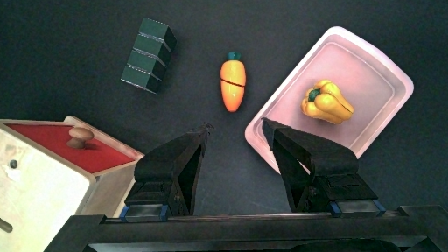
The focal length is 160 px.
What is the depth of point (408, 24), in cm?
23.9
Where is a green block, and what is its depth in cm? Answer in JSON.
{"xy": [161, 49], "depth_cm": 22.0}
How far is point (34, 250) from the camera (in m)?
0.144
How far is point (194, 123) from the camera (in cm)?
25.1
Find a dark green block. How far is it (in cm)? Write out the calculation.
Location: (136, 76)
Edges: (138, 87), (144, 71)
Size in pixels = sqrt((144 - 138)^2 + (87 - 71)^2) = 17 px
Physical size: about 2.3 cm
Distance from the camera = focal length * physical size / size in pixels = 160 * 2.3 / 17 = 21.6 cm
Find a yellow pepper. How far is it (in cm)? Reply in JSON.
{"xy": [332, 88], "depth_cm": 19.0}
